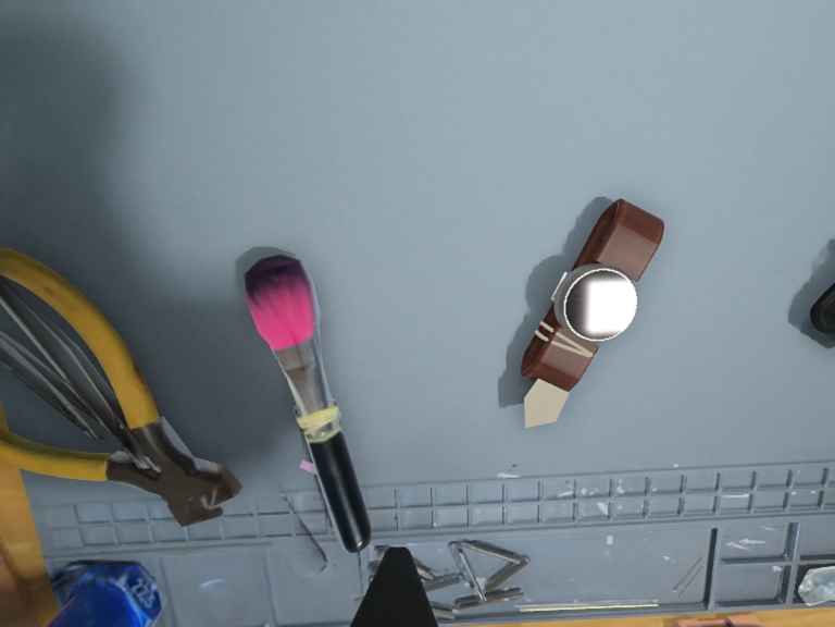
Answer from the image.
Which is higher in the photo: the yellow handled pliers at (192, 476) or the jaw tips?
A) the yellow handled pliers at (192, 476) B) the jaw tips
A)
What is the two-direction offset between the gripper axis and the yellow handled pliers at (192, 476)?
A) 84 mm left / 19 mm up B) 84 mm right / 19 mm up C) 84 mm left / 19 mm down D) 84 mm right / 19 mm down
C)
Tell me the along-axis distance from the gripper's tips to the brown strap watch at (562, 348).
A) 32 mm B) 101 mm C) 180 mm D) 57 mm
D)
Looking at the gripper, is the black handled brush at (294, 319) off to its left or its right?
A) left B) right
A)
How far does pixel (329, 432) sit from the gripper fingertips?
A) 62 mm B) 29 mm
A)
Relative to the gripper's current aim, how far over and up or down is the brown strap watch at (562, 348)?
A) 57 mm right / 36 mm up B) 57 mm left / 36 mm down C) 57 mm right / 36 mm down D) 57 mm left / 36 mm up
A)
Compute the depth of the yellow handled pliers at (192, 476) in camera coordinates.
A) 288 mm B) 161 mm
B)
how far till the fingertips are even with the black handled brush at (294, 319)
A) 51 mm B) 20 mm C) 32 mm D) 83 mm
A)
